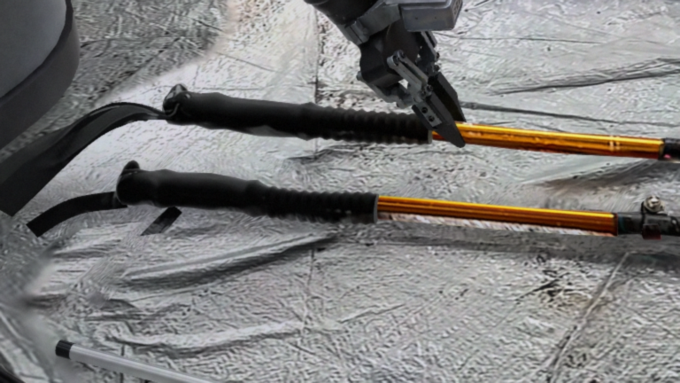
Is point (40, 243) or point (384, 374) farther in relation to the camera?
point (40, 243)

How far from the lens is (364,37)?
181.5 centimetres

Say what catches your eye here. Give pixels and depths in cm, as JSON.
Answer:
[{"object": "orange hiking pole", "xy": [290, 122], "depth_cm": 191.6}]

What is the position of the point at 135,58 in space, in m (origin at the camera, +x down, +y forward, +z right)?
(-0.126, 2.120, -0.195)

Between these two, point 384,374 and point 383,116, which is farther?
point 383,116

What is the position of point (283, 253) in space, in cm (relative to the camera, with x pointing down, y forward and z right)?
(5.2, 188.2, -4.7)

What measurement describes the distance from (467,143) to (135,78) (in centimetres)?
36.7

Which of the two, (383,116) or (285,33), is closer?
(383,116)

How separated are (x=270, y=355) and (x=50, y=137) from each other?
1.036ft

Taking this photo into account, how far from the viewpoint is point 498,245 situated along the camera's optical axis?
1865 mm

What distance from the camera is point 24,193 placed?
1.901 metres

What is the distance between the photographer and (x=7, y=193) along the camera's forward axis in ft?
6.248

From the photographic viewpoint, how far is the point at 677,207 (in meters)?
1.882

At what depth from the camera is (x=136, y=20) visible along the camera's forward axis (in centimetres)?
216.9

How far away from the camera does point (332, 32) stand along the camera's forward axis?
6.969ft

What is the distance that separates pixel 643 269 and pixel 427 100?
22.6 centimetres

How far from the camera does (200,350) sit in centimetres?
179.8

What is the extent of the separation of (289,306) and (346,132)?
0.558 ft
